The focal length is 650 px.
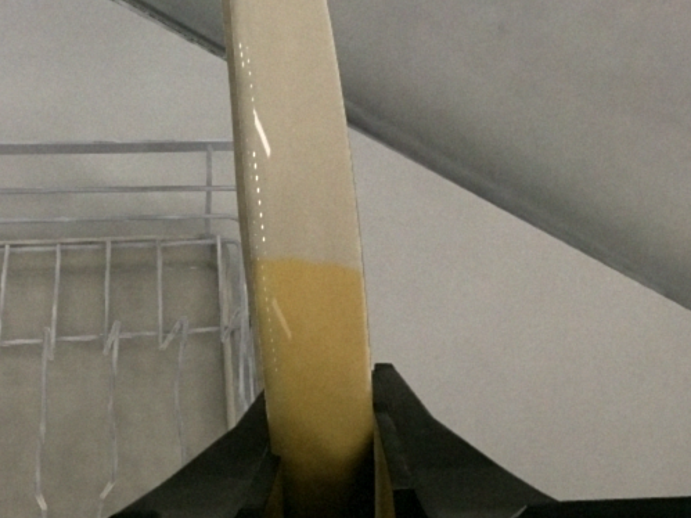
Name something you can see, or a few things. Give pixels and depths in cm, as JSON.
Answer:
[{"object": "beige plate", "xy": [320, 432], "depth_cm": 9.5}]

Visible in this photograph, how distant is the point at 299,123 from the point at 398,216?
460 mm

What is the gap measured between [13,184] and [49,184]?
0.025m

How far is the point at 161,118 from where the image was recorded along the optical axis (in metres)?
0.549

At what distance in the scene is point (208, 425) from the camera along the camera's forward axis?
1.434 feet

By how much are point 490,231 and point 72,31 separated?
0.399m

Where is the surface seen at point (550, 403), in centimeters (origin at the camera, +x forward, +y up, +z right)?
(50.1, -11.2, 15.9)

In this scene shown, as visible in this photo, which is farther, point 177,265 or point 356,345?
point 177,265

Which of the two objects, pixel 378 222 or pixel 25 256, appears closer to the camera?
pixel 25 256

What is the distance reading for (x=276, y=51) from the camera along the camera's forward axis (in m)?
0.093

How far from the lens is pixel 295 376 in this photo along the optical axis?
0.091m

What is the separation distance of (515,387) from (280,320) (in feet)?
1.463

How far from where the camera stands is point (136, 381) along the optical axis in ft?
1.452

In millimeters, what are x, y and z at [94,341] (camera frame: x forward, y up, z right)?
(449, -55, -168)

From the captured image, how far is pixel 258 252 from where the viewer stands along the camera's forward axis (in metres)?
0.088

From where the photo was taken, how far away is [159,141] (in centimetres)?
36.7

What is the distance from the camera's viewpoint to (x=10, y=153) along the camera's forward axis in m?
0.358
